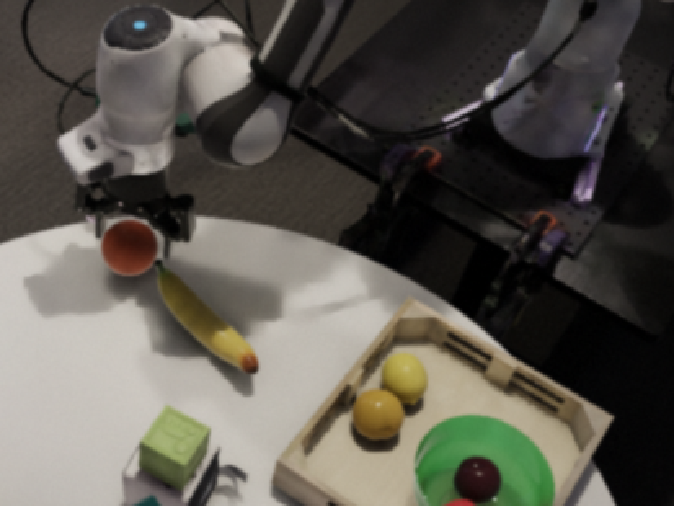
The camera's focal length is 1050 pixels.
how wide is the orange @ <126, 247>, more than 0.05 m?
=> Yes
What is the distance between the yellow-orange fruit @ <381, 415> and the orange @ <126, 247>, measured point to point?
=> About 0.38 m
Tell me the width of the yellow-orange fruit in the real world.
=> About 0.06 m
